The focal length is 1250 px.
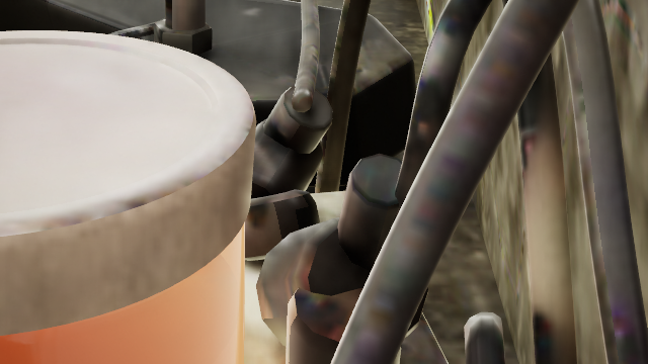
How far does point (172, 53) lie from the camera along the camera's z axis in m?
0.246

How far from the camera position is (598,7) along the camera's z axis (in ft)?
0.604

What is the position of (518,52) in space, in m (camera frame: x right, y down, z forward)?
(0.023, -0.015, 0.145)

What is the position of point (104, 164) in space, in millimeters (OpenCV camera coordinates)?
(-35, -3, 201)

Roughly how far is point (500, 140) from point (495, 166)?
205 millimetres

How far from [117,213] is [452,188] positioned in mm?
57

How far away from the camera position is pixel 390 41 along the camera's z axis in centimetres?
39.6

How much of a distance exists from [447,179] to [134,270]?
2.37 inches

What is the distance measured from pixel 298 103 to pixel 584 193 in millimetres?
132

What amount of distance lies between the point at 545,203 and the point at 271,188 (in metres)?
0.115

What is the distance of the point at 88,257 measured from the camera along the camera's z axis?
0.605 ft

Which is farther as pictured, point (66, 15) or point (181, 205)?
point (66, 15)

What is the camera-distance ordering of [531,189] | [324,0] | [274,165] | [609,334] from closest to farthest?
1. [609,334]
2. [531,189]
3. [274,165]
4. [324,0]

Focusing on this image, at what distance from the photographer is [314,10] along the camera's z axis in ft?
1.217

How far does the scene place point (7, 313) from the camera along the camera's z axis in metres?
0.183

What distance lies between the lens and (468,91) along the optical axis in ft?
0.492

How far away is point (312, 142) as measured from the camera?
0.310m

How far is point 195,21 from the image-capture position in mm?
388

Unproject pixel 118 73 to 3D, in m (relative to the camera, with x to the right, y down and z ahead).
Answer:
(-0.039, -0.021, 0.238)

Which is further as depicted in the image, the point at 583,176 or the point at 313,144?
the point at 313,144

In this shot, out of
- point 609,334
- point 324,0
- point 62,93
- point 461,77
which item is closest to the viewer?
point 609,334
